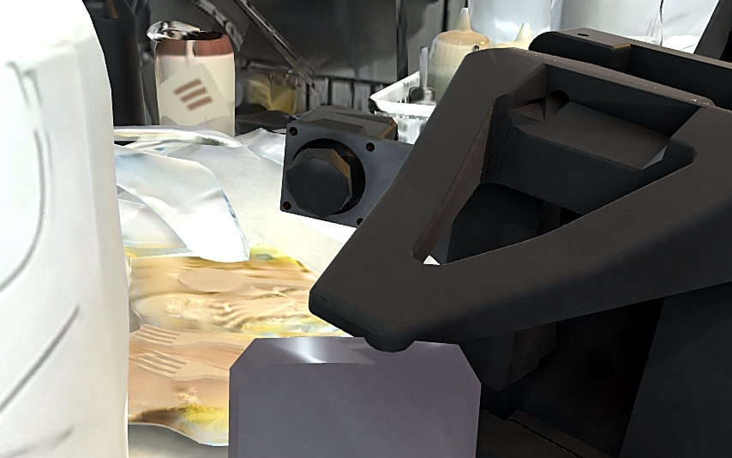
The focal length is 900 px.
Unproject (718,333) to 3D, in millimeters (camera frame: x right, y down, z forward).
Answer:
(63, 18, 158)

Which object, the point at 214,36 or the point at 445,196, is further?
the point at 214,36

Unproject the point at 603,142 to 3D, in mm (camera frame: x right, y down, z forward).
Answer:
(41, -15, 154)

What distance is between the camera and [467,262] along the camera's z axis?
12.1cm

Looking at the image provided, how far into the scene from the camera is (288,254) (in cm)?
66.5

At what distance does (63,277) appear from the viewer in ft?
1.114

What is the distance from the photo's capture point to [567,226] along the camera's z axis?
12.8 cm

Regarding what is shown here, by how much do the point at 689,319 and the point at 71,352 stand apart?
10.25 inches

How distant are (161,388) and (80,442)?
0.416ft

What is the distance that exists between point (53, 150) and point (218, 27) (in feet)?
2.302

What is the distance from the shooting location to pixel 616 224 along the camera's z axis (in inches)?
4.98

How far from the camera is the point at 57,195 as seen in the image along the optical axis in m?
0.329

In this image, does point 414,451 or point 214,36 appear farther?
point 214,36

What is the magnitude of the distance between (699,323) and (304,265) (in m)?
0.501

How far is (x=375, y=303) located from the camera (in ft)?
0.370

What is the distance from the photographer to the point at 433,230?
13.4 centimetres

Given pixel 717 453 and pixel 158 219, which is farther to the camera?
pixel 158 219
